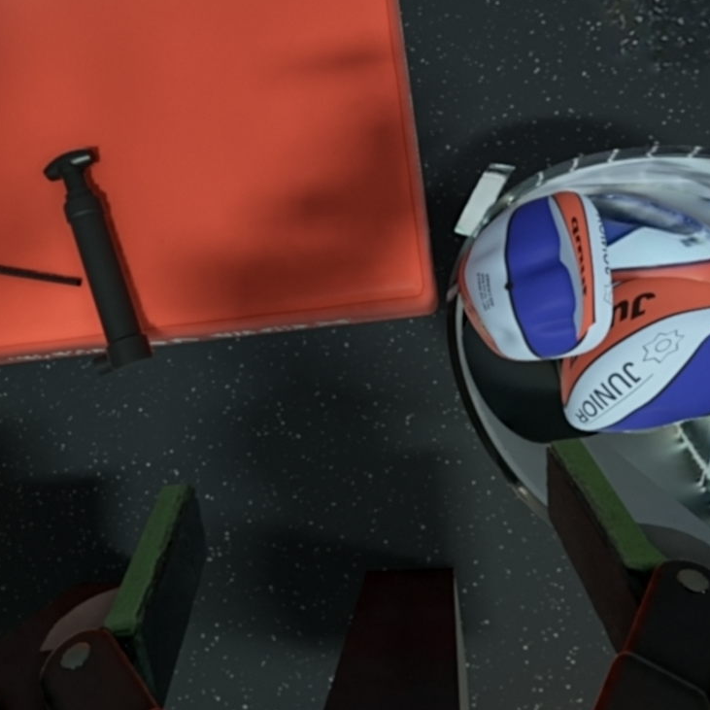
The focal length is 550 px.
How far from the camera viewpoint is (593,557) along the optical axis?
0.396ft

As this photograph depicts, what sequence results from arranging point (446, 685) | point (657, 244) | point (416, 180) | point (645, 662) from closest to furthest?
point (645, 662)
point (416, 180)
point (657, 244)
point (446, 685)

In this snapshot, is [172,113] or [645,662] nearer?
[645,662]

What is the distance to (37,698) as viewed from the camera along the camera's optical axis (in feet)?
0.338

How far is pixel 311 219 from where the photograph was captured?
48.6cm

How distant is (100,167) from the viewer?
0.517 m

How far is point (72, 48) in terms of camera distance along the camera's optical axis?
1.691 feet

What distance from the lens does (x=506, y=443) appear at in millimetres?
682

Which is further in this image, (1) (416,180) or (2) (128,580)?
(1) (416,180)

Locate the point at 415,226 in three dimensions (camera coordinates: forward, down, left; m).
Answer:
(0.476, -0.119, -0.054)

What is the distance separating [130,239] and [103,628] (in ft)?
1.543

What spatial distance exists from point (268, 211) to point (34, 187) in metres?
0.248

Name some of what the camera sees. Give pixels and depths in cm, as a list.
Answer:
- black hand pump (111, 276): 48.8 cm

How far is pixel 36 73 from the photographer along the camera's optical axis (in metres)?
0.523

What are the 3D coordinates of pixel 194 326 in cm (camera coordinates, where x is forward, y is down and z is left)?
(52.7, -3.3, 15.3)

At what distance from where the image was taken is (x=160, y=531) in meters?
0.129

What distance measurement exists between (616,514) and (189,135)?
0.502m

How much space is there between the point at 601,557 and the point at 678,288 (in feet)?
1.627
